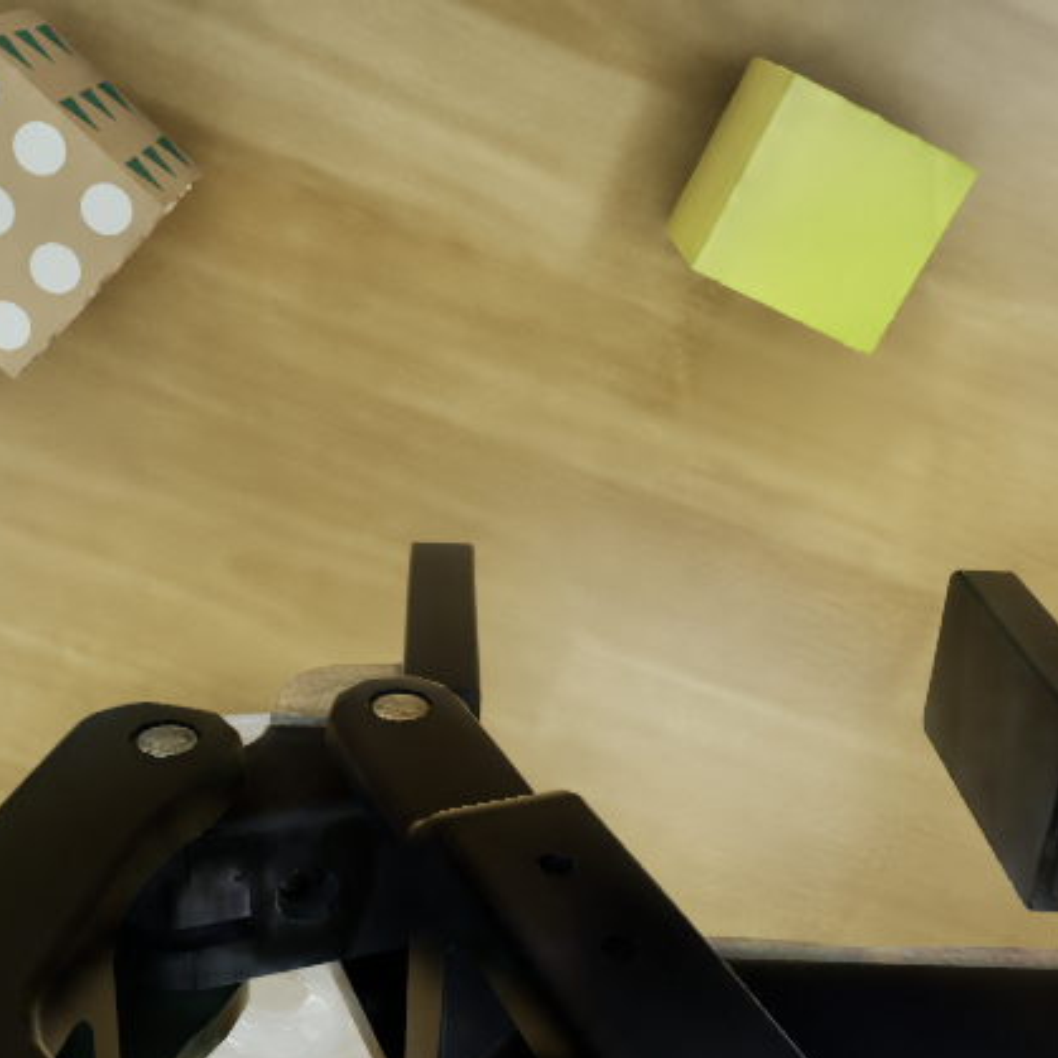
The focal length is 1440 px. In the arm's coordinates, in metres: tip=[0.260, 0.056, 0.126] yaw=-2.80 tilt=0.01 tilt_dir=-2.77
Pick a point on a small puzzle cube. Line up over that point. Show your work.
Small puzzle cube: pixel (51, 157)
Where the gripper would land: (647, 470)
Gap right in the picture: about -0.078 m
Gap up in the picture: about 0.046 m
Picture right, in the arm's axes = (cos(yaw), sin(yaw)) = (cos(-2.80), sin(-2.80)) = (-0.942, -0.335)
Picture up, in the arm's axes = (-sin(yaw), cos(yaw)) = (0.335, -0.942)
Move = gap right * picture right + gap up * picture up = -0.078 * (-0.942, -0.335) + 0.046 * (0.335, -0.942) = (0.089, -0.017) m
Goal = tip + move = (0.260, 0.056) + (0.089, -0.017) = (0.349, 0.039) m
Length of the move = sqrt(0.089^2 + (-0.017)^2) = 0.091 m
Lined up already (within 0.02 m)? 0.091 >= 0.02, so no
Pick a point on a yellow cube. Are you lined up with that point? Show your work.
Yellow cube: pixel (859, 195)
Where the gripper would land: (647, 470)
Gap right in the picture: about 0.018 m
Gap up in the picture: about 0.045 m
Picture right, in the arm's axes = (cos(yaw), sin(yaw)) = (cos(-2.80), sin(-2.80)) = (-0.942, -0.335)
Picture up, in the arm's axes = (-sin(yaw), cos(yaw)) = (0.335, -0.942)
Move = gap right * picture right + gap up * picture up = 0.018 * (-0.942, -0.335) + 0.045 * (0.335, -0.942) = (-0.002, -0.048) m
Goal = tip + move = (0.260, 0.056) + (-0.002, -0.048) = (0.258, 0.008) m
Length of the move = sqrt((-0.002)^2 + (-0.048)^2) = 0.048 m
Lined up (within 0.02 m)? 0.048 >= 0.02, so no
